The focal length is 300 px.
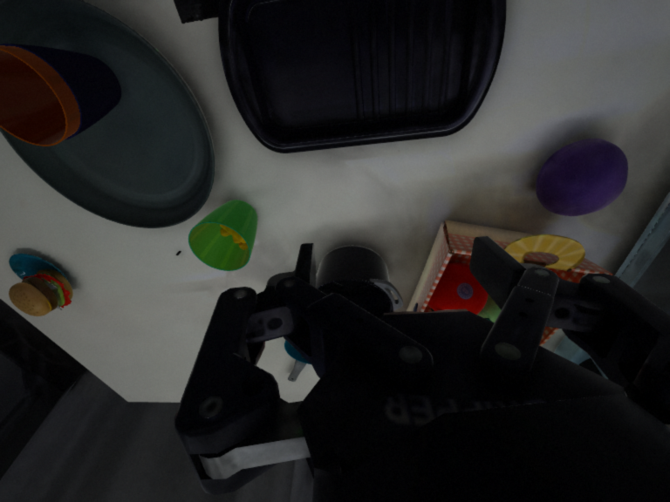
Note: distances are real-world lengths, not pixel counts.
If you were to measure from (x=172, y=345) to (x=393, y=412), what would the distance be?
73.2 centimetres

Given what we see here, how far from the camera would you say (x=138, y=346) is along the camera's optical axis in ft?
2.25

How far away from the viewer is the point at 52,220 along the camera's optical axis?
47.2 cm

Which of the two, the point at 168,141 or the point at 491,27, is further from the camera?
the point at 168,141

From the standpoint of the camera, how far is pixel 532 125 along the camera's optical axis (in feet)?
1.08

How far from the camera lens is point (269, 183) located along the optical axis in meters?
0.40

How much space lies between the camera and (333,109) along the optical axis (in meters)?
0.33

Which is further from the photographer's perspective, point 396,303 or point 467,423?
point 396,303

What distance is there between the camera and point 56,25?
30.2 centimetres

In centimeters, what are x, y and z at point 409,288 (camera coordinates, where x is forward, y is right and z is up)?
(49.8, 12.4, -6.2)

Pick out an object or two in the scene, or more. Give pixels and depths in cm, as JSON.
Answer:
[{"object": "small blue plate", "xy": [29, 267], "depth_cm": 53.7}, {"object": "purple oval toy", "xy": [566, 191], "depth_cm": 31.2}, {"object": "dark cup", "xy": [81, 71], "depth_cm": 27.8}, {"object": "toy hamburger", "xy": [30, 298], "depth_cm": 49.3}, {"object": "green cup", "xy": [246, 220], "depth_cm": 38.4}]

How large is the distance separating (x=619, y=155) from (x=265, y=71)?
366 millimetres

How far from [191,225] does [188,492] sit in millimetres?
1140

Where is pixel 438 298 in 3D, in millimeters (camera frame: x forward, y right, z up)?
(407, 141, -65)

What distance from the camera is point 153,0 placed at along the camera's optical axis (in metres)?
0.29

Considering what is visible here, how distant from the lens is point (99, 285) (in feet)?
1.84

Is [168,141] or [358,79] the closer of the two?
[358,79]

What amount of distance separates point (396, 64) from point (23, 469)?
2.03 m
